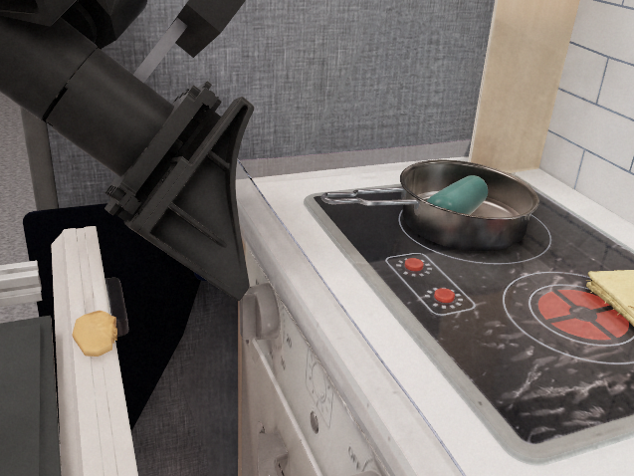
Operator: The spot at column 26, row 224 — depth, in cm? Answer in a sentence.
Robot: The camera's distance to the spot at column 26, row 224 comes out to 56.5 cm.
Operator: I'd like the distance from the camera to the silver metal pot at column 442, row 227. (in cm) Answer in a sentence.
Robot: From the lens, the silver metal pot at column 442, row 227 is about 43.3 cm away.
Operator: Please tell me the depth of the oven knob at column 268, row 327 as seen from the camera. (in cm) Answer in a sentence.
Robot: The distance from the camera to the oven knob at column 268, row 327 is 46.0 cm.
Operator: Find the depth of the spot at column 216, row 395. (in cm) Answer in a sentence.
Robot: From the viewpoint of this photo, the spot at column 216, row 395 is 73.8 cm away.
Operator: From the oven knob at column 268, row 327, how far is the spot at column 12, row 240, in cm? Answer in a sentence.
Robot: Measured in 3D, the distance from the oven knob at column 268, row 327 to the spot at column 12, row 240 is 145.6 cm.
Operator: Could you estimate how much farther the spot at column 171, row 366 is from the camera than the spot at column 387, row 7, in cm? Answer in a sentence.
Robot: Behind the spot at column 387, row 7, at a greater camera distance, sits the spot at column 171, row 366, by 9.8 cm.
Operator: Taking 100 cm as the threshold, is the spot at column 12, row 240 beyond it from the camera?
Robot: yes
